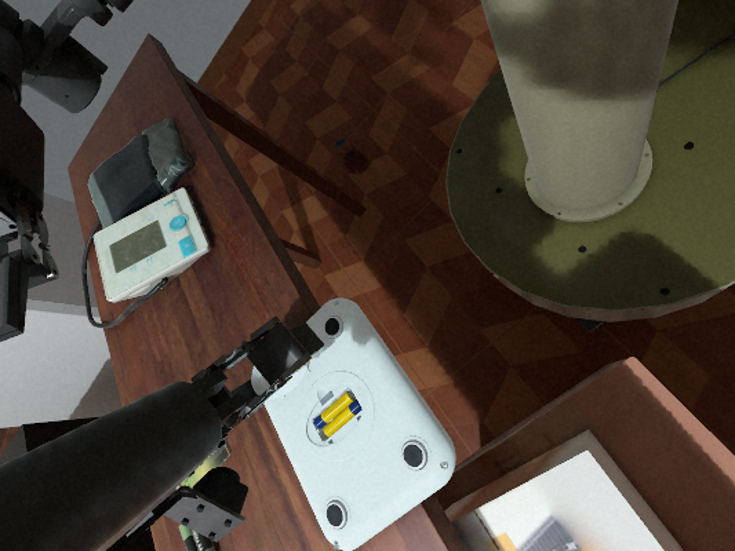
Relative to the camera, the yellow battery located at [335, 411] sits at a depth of 32.9 cm.
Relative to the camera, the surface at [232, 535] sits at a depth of 37.1 cm.
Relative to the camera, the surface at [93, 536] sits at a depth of 12.4 cm.
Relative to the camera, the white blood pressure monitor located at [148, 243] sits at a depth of 48.0 cm.
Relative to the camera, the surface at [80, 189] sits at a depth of 70.8 cm.
